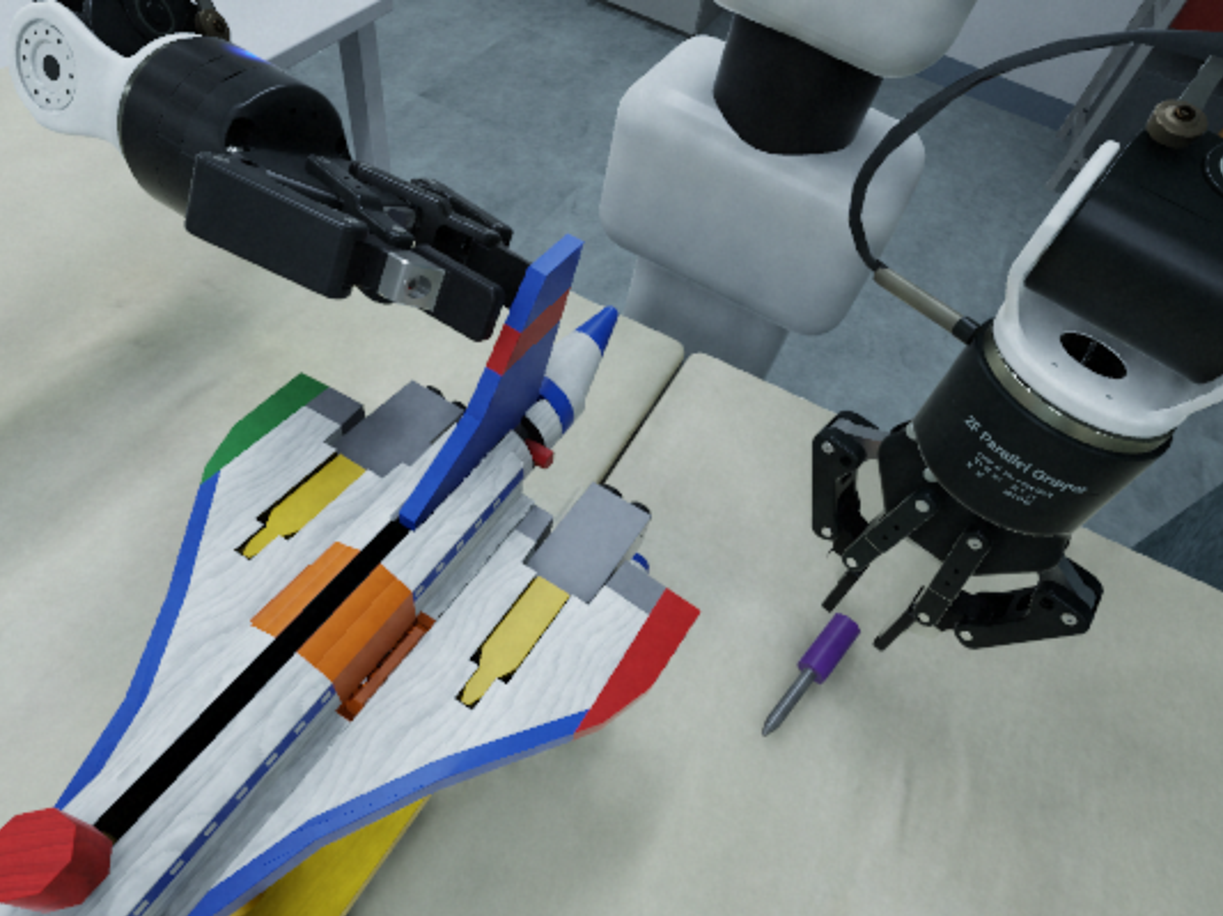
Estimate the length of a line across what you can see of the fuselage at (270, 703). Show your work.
True size ≈ 4.9 cm
Edges: (221, 654), (322, 755)
Size in the image = √((322 − 221)² + (755 − 654)²) = 143 px
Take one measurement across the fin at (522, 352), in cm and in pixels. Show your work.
True size ≈ 11.4 cm
Edges: (445, 500), (582, 241)
Size in the image = √((582 − 445)² + (500 − 241)²) = 293 px
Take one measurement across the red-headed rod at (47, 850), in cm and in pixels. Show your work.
True size ≈ 2.7 cm
Edges: (34, 911), (57, 808)
Size in the image = √((57 − 34)² + (911 − 808)²) = 106 px
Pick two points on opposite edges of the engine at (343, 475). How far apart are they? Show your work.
True size ≈ 11.8 cm
Edges: (243, 557), (442, 395)
Size in the image = √((442 − 243)² + (557 − 395)²) = 257 px
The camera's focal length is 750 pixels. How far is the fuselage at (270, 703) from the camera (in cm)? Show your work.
Depth = focal length × true size ÷ size in the image = 750 × 4.9 ÷ 143 = 25.7 cm
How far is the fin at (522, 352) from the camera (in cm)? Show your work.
Depth = focal length × true size ÷ size in the image = 750 × 11.4 ÷ 293 = 29.2 cm
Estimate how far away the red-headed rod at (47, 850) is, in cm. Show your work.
Depth = focal length × true size ÷ size in the image = 750 × 2.7 ÷ 106 = 19.1 cm
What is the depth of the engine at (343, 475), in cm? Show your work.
Depth = focal length × true size ÷ size in the image = 750 × 11.8 ÷ 257 = 34.4 cm
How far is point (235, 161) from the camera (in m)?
0.258
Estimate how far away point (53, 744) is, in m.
0.345
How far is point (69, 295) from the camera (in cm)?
49.7
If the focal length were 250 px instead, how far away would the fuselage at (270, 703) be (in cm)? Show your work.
Depth = focal length × true size ÷ size in the image = 250 × 4.9 ÷ 143 = 8.6 cm
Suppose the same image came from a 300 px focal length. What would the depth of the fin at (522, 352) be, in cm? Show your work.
Depth = focal length × true size ÷ size in the image = 300 × 11.4 ÷ 293 = 11.7 cm
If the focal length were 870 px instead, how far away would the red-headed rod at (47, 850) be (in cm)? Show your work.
Depth = focal length × true size ÷ size in the image = 870 × 2.7 ÷ 106 = 22.2 cm
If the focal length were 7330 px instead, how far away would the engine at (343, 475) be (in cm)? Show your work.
Depth = focal length × true size ÷ size in the image = 7330 × 11.8 ÷ 257 = 336.6 cm
